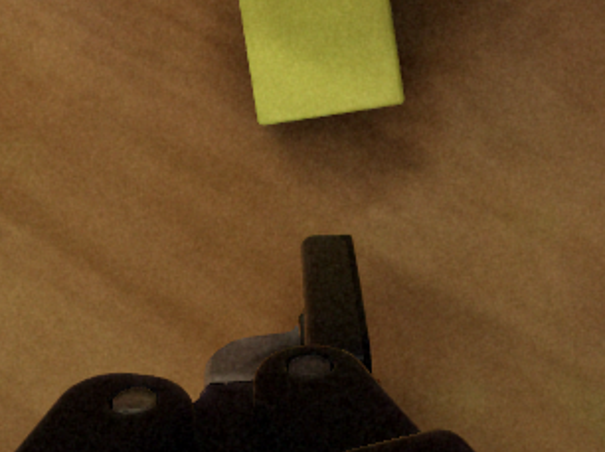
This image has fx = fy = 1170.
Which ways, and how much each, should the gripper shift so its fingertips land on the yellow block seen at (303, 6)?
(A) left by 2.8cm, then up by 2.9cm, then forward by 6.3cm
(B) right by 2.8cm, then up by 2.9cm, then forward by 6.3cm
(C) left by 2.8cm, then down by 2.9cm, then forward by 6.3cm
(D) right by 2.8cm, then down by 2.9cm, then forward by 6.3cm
A
